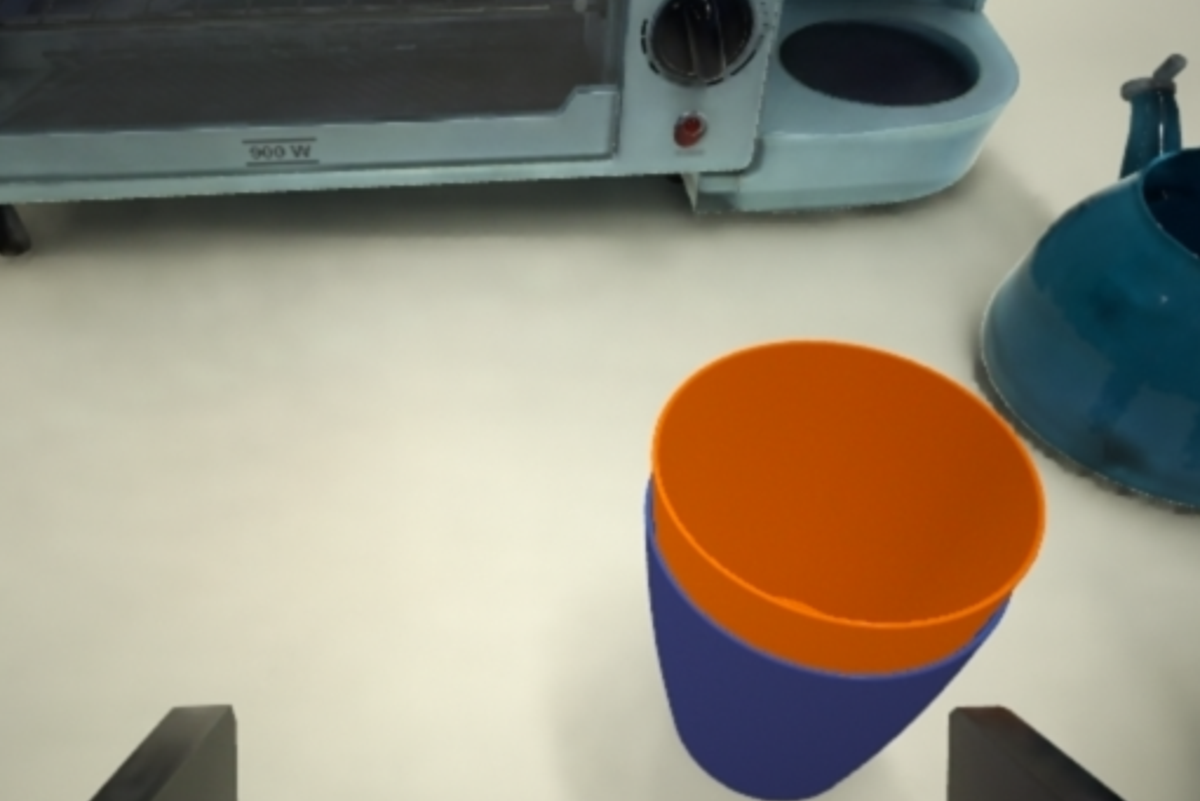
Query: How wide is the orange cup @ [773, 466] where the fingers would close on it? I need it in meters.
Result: Probably around 0.078m.
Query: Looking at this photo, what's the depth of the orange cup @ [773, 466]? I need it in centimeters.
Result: It's 26.7cm away.
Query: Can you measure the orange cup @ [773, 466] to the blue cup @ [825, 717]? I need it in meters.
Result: Estimated: 0.069m.
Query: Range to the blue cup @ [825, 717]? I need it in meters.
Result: That's 0.216m.
